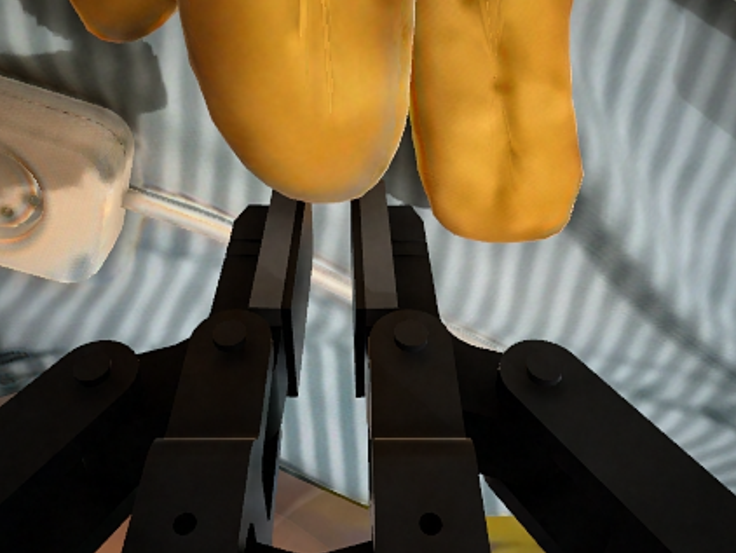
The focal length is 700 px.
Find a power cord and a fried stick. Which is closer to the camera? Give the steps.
Power cord: at (185, 217), depth ≈ 23.9 cm
Fried stick: at (304, 40), depth ≈ 10.4 cm
Depths: 10.4 < 23.9
Closer to the camera: fried stick
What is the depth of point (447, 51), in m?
0.189
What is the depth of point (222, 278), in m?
0.120
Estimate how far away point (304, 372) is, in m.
0.276
